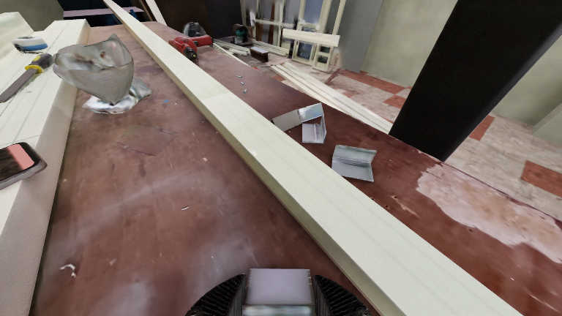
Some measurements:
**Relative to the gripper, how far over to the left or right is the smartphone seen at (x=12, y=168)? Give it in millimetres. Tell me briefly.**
Best guess: 297 millimetres to the left.

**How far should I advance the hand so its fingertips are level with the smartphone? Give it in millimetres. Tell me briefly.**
36 millimetres ahead.

